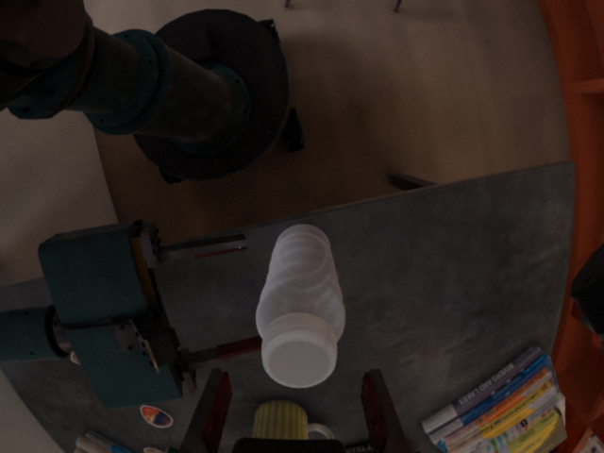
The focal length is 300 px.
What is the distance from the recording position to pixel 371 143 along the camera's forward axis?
1.021 metres

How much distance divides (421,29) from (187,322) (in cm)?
117.2

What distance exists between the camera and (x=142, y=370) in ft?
0.647

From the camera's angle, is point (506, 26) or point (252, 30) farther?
point (506, 26)

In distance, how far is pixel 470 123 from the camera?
995 millimetres

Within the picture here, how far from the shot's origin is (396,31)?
2.989 feet

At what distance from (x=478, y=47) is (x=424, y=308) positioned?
111.9 cm

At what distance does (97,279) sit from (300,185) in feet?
2.995

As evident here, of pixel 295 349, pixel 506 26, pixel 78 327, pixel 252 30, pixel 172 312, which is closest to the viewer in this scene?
pixel 295 349

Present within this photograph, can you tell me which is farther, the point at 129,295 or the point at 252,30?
the point at 252,30

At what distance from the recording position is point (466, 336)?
1.209 feet

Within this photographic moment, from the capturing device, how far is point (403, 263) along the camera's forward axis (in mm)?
338

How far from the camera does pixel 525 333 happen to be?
373 millimetres

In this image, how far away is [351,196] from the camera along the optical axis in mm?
1070

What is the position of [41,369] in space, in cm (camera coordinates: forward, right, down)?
(40.0, -51.6, 28.4)

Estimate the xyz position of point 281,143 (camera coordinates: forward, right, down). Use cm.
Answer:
(102.1, -7.0, -28.4)

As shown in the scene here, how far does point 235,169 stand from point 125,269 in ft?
2.066
